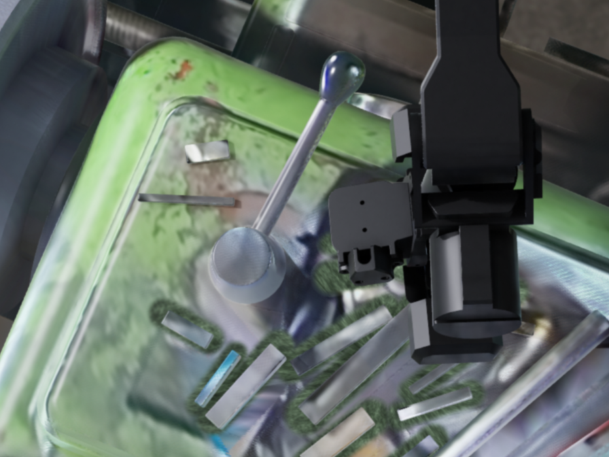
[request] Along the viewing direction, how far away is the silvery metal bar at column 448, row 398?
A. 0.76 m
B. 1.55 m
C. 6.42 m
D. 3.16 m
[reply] B.
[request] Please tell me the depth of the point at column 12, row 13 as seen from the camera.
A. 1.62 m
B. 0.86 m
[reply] A.
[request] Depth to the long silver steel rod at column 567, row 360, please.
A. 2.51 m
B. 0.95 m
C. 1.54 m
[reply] C.
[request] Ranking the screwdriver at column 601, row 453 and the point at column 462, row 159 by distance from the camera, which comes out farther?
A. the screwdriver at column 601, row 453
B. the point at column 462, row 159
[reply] A.
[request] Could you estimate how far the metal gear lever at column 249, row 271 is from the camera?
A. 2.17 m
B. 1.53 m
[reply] B.
